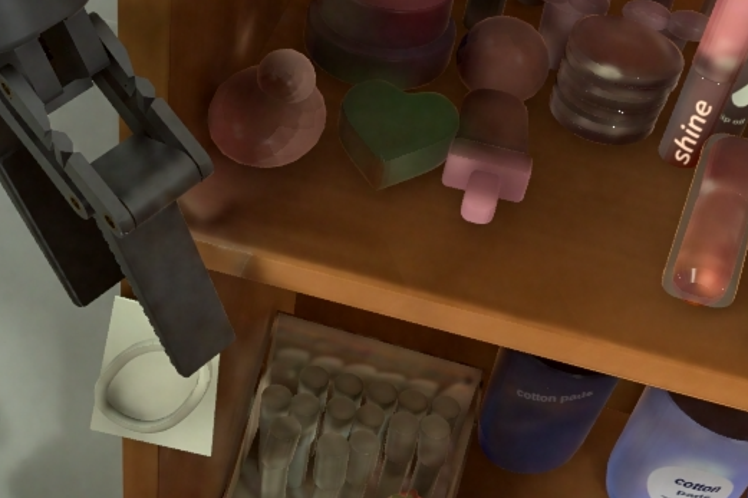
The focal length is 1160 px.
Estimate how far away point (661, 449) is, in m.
0.79
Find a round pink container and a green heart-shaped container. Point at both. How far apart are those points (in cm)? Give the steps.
Round pink container: at (266, 94), depth: about 47.9 cm
Green heart-shaped container: at (366, 122), depth: about 49.3 cm
Gap in the image plane: about 4.3 cm
Depth gap = 49.3 - 47.9 = 1.4 cm
Straight-line distance = sqrt(gap in the image plane^2 + depth gap^2) = sqrt(4.3^2 + 1.4^2) = 4.5 cm
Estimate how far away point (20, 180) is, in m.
0.38
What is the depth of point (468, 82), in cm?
54.1
